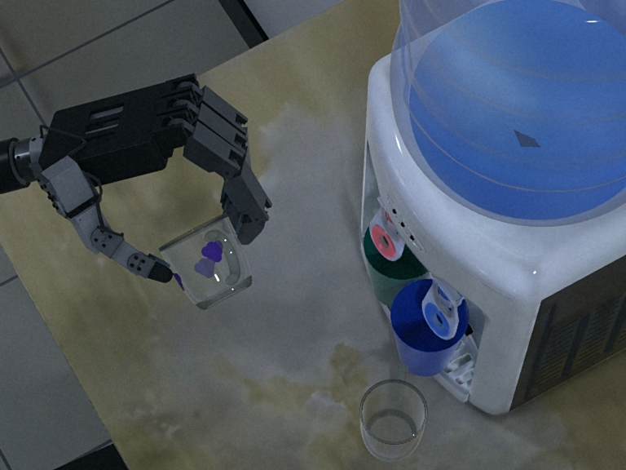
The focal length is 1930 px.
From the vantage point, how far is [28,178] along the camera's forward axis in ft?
6.072

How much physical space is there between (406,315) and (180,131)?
0.377m

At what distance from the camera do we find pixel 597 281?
179.2 centimetres

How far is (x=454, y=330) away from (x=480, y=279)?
0.172m

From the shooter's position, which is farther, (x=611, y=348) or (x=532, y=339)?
(x=611, y=348)

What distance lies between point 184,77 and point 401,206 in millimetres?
243

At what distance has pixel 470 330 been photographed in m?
2.050

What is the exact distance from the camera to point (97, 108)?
1.859m

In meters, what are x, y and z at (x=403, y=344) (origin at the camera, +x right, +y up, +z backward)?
(0.091, -0.111, -1.949)

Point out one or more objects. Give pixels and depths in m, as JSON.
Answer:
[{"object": "clear glass mug", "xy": [223, 259], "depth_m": 1.816}]

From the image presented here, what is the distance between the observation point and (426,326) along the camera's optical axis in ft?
6.761

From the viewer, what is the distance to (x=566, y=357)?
6.492 feet

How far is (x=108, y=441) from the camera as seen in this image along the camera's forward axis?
280.8cm

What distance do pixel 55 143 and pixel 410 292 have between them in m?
0.403

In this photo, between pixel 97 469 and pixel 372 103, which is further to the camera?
pixel 97 469

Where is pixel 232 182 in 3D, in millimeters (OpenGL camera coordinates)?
(-75, 49, -1800)

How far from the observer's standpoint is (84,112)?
186.2 cm

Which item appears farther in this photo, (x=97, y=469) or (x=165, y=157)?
(x=97, y=469)
